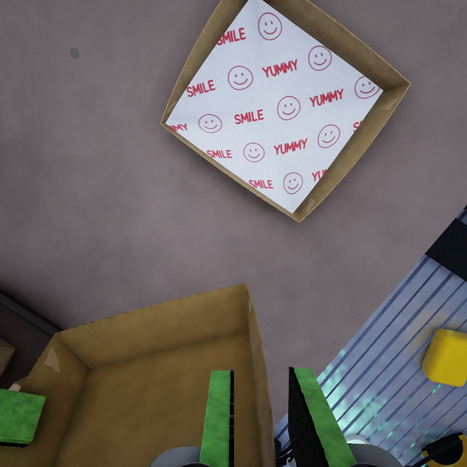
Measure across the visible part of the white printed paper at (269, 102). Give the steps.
True size: about 12.8 cm
Endpoints: (207, 57), (339, 153)
Apparent size = sqrt((339 - 207)^2 + (153 - 57)^2) = 163 px
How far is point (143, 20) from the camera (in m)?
0.254
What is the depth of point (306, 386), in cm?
9.1
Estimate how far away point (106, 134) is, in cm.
28.7
